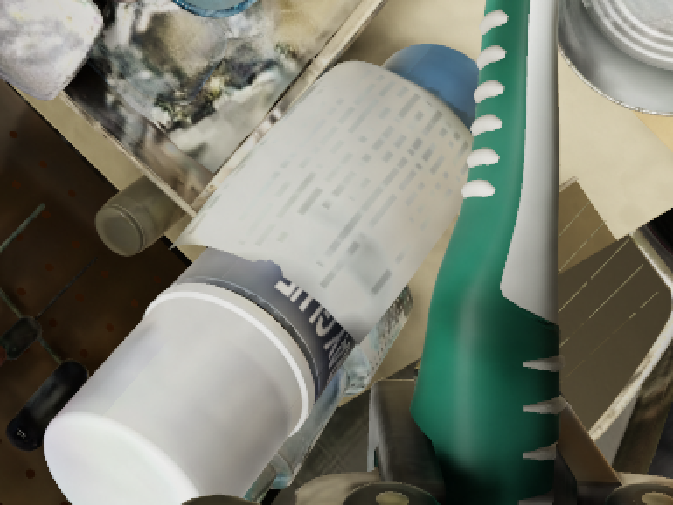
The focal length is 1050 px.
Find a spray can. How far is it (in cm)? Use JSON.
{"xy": [312, 255], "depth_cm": 36.7}
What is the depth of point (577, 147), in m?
0.481
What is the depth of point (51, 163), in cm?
66.3
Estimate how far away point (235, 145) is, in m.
0.557
